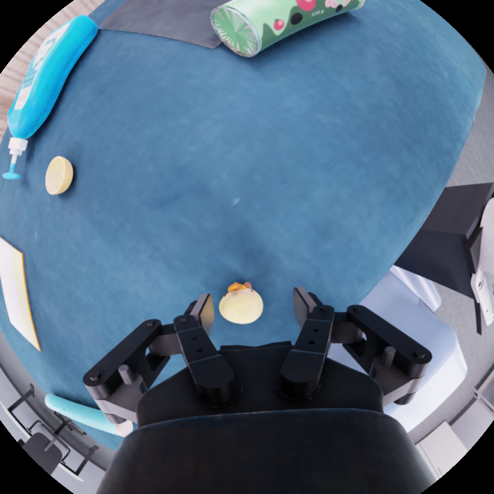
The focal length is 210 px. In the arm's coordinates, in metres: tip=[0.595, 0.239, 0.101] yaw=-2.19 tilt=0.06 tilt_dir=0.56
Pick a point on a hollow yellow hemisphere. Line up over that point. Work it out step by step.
Hollow yellow hemisphere: at (54, 171)
Where the gripper would land: (253, 300)
Offset right in the image: about -0.244 m
Offset up in the image: about 0.153 m
Image right, in the arm's axes = (cos(yaw), sin(yaw)) = (cos(-2.19), sin(-2.19)) = (-0.580, -0.814)
Image up, in the arm's axes = (-sin(yaw), cos(yaw)) = (0.814, -0.580)
Move = offset right * image right + offset up * image up = -0.244 * (-0.580, -0.814) + 0.153 * (0.814, -0.580) = (0.266, 0.110) m
Target = tip + move = (0.595, 0.239) + (0.266, 0.110) = (0.861, 0.349) m
Length of the move = sqrt(0.266^2 + 0.110^2) = 0.288 m
Lined up before the move (within 0.02 m)? 0.288 >= 0.02, so no
